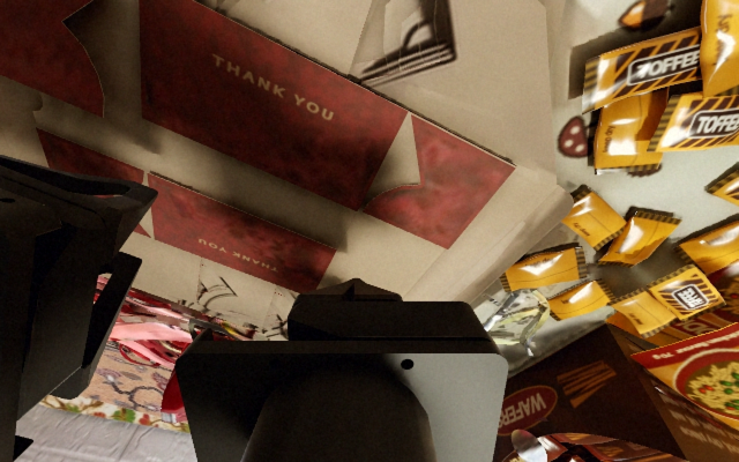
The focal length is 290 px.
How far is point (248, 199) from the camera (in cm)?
20.4
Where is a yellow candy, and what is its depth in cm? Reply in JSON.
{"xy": [604, 82], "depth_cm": 13.7}
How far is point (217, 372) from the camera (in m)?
0.090
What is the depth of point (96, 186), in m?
0.140
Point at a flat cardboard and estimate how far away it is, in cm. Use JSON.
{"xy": [479, 49], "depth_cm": 13.3}
